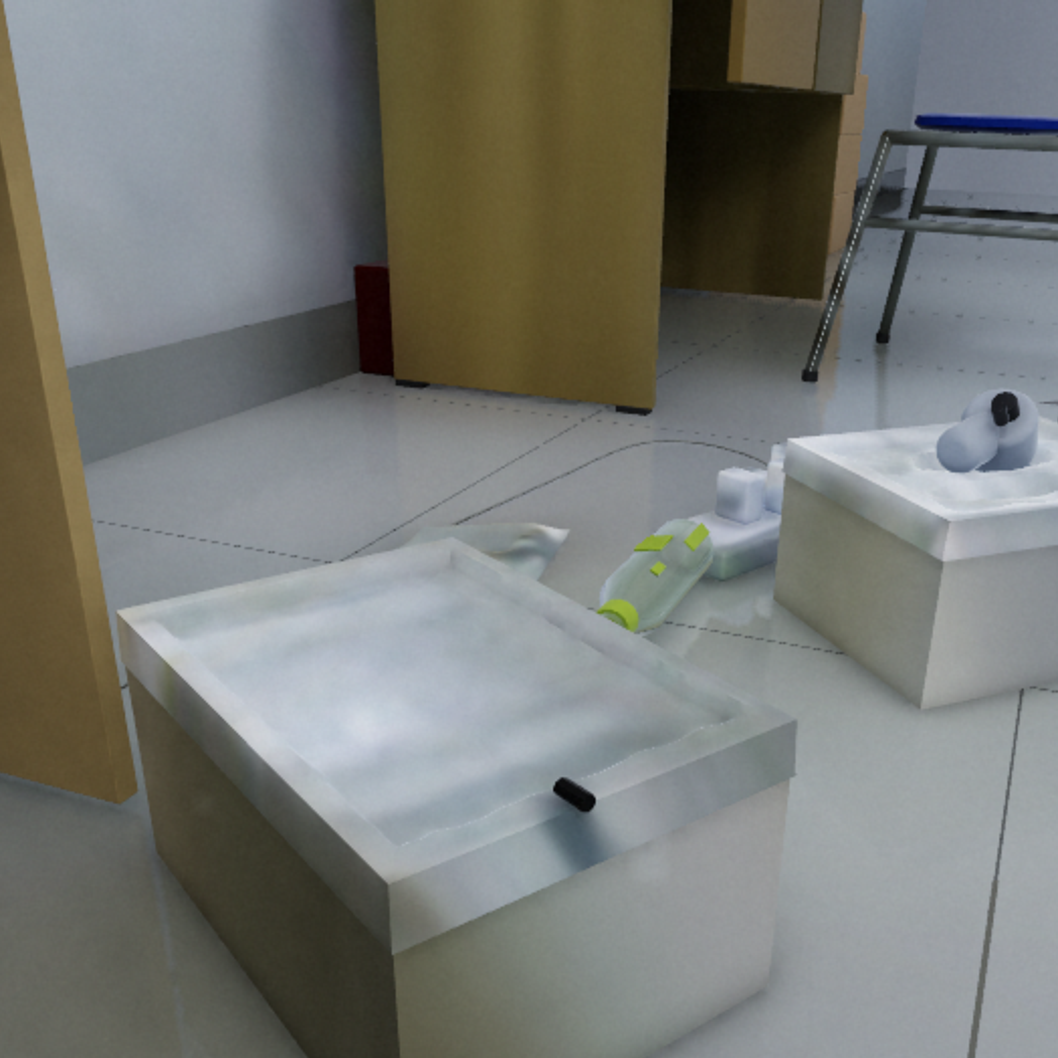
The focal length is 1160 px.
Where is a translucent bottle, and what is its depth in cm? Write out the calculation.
Location: (641, 582)
Endpoints: (633, 555), (683, 597)
Size in pixels = √((683 − 633)² + (597 − 555)²) = 65 px
True size ≈ 5.5 cm
Depth = focal length × true size / size in pixels = 1160 × 5.5 / 65 = 98.2 cm
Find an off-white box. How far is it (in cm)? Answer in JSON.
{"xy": [863, 604], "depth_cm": 87.9}
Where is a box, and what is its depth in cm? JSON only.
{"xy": [398, 1034], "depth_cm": 41.5}
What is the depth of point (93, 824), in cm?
67.1
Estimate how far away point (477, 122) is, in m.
1.526
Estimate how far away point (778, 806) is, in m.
0.515
